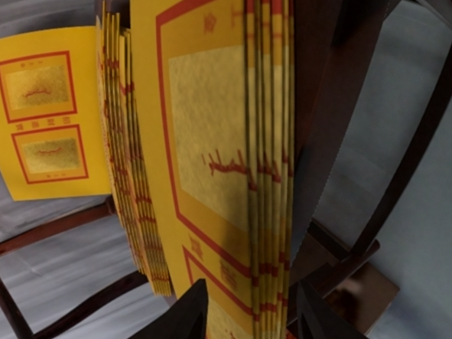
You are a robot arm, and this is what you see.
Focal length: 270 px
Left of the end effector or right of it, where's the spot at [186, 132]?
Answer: left
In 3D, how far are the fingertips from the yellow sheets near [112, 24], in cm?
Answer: approx. 21.8 cm
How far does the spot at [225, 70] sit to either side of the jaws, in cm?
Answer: 0.8 cm left
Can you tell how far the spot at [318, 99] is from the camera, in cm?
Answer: approx. 9.1 cm
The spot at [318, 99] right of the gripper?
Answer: yes
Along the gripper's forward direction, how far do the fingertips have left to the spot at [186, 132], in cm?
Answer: approx. 3.2 cm
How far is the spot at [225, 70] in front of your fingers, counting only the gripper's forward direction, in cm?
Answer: approx. 0.7 cm
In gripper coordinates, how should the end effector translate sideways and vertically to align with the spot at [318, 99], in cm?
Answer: 2.4 cm right, 8.0 cm up
